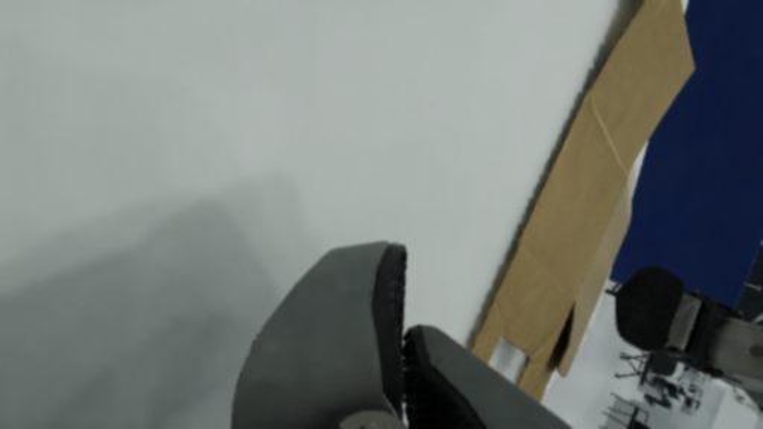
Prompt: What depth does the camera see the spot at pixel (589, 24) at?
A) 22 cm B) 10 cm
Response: A)

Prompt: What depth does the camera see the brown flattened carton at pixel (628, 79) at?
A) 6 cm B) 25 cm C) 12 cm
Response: B)

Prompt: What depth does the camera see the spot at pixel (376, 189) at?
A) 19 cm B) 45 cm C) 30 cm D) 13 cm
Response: D)

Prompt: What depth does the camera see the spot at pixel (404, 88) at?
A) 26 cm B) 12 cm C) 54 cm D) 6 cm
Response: B)

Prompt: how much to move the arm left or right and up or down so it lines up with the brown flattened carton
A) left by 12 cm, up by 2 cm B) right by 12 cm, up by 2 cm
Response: B)

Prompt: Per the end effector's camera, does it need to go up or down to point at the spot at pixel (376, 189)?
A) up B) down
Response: A)

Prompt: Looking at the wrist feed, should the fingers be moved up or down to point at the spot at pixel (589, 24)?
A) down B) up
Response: B)

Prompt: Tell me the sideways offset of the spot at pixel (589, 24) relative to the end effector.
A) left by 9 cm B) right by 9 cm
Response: B)

